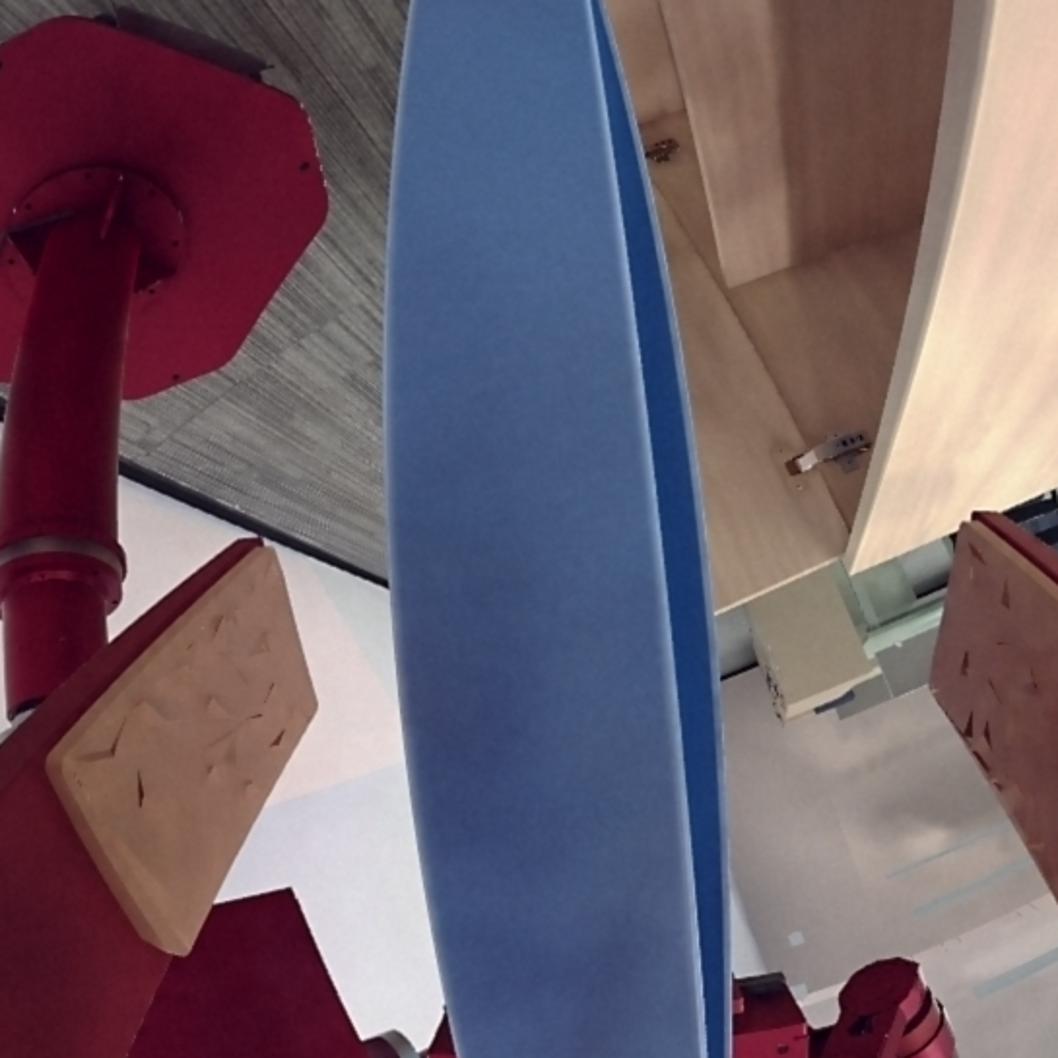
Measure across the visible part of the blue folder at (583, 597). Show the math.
Actual size ≈ 4.2 cm
Opposite edges: (392, 615), (712, 586)
Apparent size = sqrt((712 - 392)^2 + (615 - 586)^2) = 321 px
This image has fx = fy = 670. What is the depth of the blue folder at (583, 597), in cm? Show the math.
Depth = focal length * actual size / apparent size = 670 * 4.2 / 321 = 8.8 cm
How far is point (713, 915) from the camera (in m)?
0.091
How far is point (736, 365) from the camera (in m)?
0.777
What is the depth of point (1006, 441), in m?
0.455
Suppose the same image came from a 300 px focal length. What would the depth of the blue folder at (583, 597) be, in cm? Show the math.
Depth = focal length * actual size / apparent size = 300 * 4.2 / 321 = 3.9 cm
